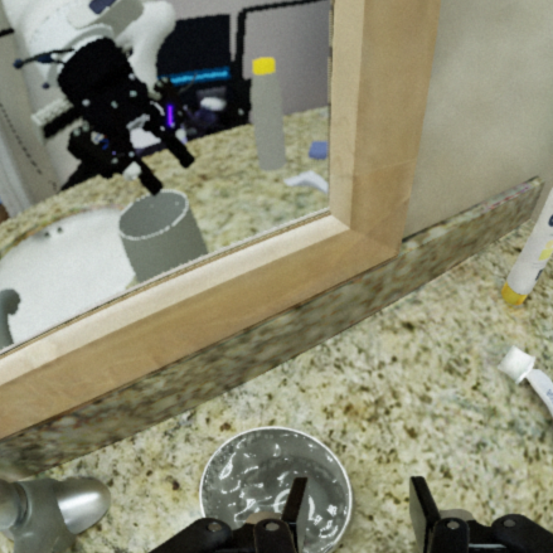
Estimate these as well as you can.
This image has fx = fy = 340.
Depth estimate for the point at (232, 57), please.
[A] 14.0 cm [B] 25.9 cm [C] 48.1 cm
A
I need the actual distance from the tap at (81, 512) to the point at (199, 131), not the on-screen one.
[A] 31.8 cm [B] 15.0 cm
A
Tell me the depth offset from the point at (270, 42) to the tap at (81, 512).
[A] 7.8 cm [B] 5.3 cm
A
